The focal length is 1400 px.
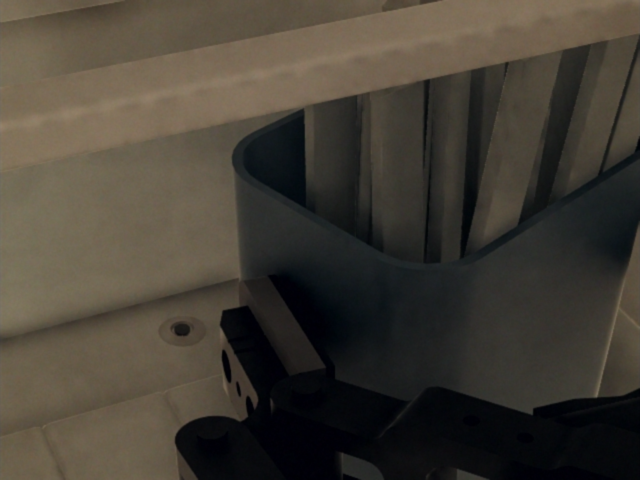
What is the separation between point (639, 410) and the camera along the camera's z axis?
228 millimetres

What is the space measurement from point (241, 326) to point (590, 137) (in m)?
0.074

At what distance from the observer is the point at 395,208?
0.256m

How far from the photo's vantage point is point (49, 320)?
348 mm

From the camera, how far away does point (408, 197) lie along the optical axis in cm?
25.7

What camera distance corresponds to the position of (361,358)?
0.866 feet

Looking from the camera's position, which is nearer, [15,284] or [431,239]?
[431,239]

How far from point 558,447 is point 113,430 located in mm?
136

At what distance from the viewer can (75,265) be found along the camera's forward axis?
34.3cm

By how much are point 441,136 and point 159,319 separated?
0.407ft

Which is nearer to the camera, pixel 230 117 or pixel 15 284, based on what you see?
pixel 230 117

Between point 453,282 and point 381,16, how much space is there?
3.29 inches

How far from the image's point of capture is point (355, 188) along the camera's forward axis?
10.73 inches

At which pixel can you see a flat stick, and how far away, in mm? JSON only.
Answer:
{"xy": [585, 151], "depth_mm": 261}

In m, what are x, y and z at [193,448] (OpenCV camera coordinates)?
(-0.020, 0.033, 0.220)

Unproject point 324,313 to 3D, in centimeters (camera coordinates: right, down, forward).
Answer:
(0.1, 1.4, 26.6)

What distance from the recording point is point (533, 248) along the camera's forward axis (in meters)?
0.261

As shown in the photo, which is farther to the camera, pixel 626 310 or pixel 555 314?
pixel 626 310
